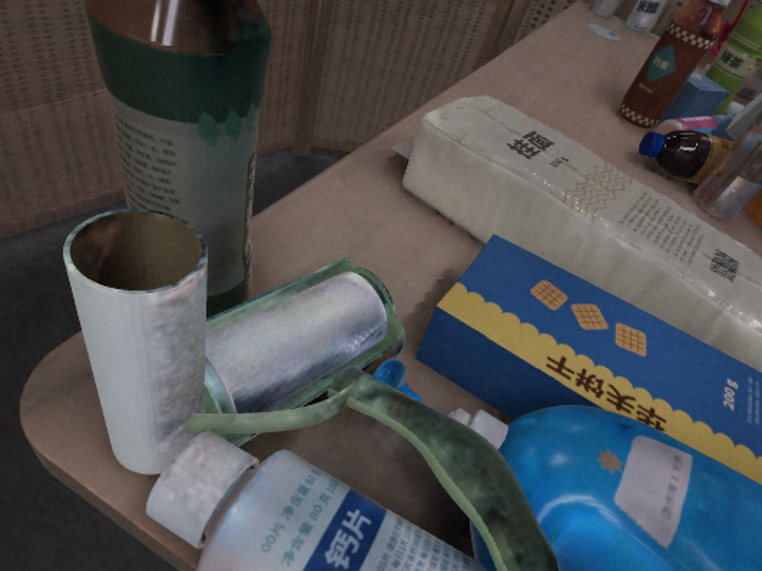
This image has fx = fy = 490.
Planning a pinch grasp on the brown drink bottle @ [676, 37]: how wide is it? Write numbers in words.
Sixty-one millimetres.

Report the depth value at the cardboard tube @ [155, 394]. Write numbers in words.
One hundred eighty-four millimetres.

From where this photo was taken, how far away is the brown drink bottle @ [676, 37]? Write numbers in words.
Six hundred thirty-five millimetres.

